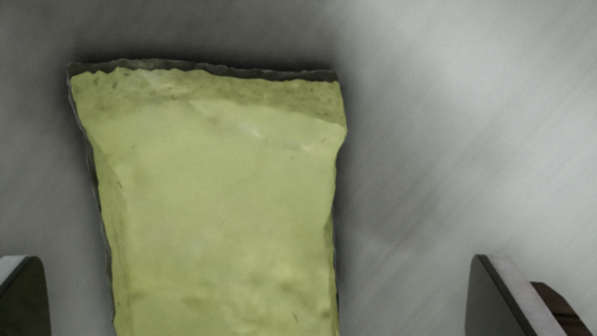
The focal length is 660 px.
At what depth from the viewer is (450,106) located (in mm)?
148

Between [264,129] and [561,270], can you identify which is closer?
[264,129]

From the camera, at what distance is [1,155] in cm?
15.0

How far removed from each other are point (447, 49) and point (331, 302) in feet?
0.196

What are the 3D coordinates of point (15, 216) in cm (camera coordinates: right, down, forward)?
(-6.6, 1.1, 15.5)

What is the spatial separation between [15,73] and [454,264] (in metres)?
0.110

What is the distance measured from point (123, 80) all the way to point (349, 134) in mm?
50

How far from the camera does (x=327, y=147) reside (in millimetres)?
128

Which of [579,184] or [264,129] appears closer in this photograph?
[264,129]

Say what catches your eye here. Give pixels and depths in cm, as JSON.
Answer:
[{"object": "yellow sponge", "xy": [179, 206], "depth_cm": 13.4}]

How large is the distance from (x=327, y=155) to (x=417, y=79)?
31mm

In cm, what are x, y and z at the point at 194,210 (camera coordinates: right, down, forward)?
(-2.1, 0.9, 13.5)

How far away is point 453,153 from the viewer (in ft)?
0.497

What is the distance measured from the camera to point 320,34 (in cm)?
14.2

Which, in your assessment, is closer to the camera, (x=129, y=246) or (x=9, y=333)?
(x=9, y=333)

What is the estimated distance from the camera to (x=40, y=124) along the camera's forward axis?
0.148m

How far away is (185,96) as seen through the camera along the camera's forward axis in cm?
12.4

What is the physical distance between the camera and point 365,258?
0.525ft
